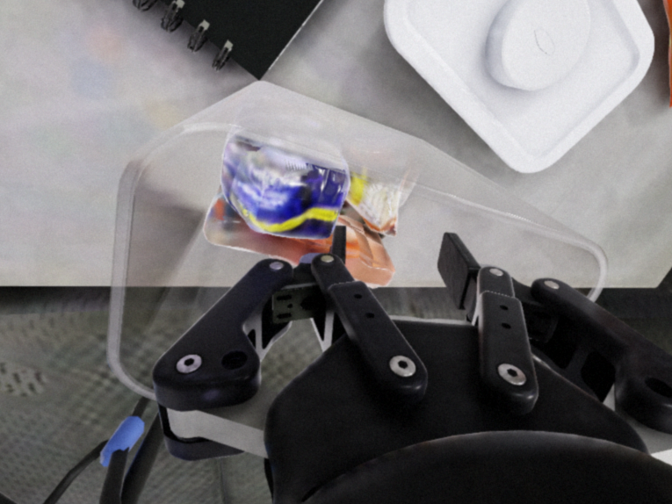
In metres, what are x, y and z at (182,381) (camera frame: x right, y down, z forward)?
(-0.033, 0.027, 0.075)

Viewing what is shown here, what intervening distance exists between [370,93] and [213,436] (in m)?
0.205

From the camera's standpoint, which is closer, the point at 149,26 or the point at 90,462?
the point at 90,462

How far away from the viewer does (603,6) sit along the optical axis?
165 mm

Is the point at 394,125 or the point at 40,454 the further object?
the point at 40,454

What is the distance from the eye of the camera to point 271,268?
11.8cm

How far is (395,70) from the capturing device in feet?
0.668

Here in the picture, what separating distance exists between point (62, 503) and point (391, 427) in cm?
76.7

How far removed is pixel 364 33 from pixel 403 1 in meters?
0.041

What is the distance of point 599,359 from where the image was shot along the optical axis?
0.107 meters

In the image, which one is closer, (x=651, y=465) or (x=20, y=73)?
(x=651, y=465)

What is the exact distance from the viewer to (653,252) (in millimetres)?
329

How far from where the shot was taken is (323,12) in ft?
0.594

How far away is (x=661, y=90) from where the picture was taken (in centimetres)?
23.1

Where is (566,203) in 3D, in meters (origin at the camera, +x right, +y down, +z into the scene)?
(0.205, -0.046, 0.281)

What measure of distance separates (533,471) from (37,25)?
27.3 centimetres

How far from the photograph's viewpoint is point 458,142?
237 millimetres
